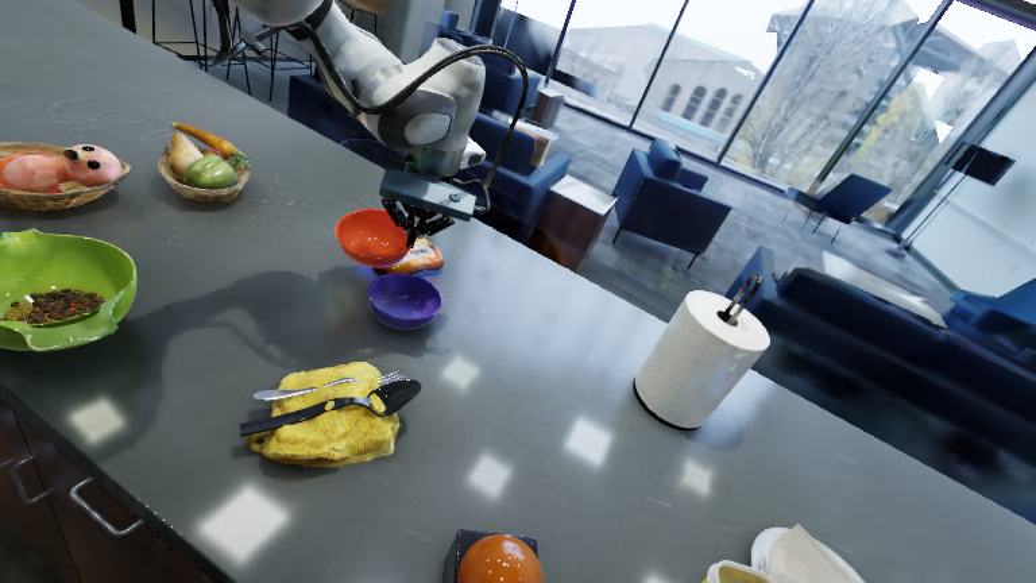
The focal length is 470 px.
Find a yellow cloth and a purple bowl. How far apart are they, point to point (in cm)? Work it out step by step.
Yellow cloth: at (310, 440), depth ≈ 58.7 cm
Purple bowl: at (409, 312), depth ≈ 91.2 cm
Difference across the image ≈ 15.2 cm
Depth difference = 91.2 − 58.7 = 32.5 cm
Total distance = √(difference across the image² + depth difference²) = √(15.2² + 32.5²) = 35.9 cm
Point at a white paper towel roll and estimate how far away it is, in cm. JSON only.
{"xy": [704, 371], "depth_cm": 80.8}
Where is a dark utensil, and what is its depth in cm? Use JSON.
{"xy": [409, 387], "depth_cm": 68.1}
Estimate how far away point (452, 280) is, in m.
1.052
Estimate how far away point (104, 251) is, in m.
0.691
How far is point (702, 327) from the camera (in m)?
0.789
